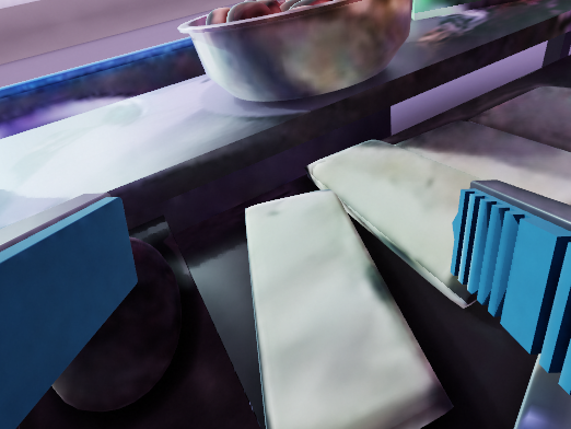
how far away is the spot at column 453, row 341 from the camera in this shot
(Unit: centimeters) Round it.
16 centimeters
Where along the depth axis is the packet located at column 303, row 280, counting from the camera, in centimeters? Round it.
18 centimeters
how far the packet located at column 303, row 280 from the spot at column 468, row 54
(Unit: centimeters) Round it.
33 centimeters
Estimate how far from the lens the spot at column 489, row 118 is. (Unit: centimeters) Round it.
30 centimeters
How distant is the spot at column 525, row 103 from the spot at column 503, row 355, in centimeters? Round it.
26 centimeters
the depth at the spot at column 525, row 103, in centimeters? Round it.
31 centimeters
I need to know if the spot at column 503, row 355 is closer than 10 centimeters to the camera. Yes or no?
No
